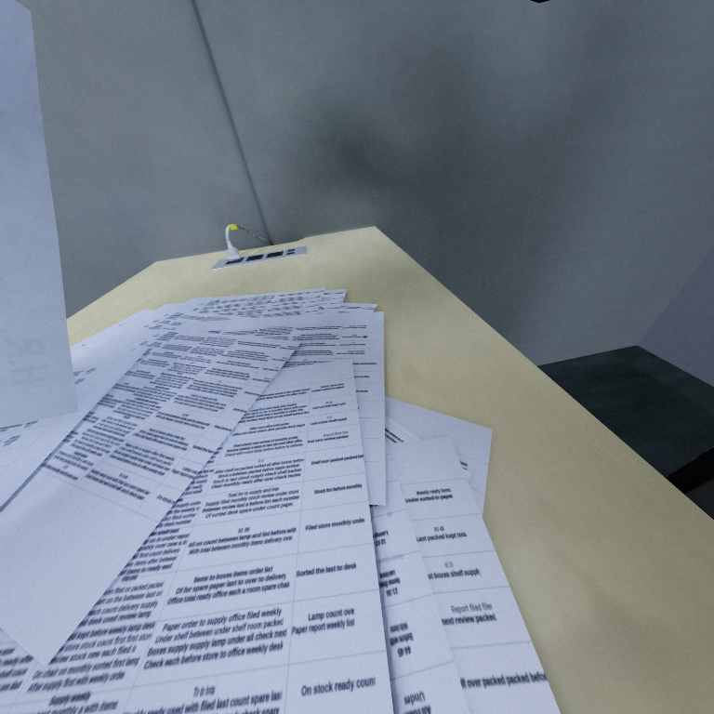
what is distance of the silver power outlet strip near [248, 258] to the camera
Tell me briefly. Depth: 553 mm.
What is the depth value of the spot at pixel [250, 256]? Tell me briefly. 570 mm, roughly.
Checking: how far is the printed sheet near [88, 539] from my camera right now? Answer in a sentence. It's roughly 125 mm from the lens.
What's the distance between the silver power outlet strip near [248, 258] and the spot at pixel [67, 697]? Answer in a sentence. They're about 600 mm apart.
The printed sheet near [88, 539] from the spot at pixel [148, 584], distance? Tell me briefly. approx 48 mm
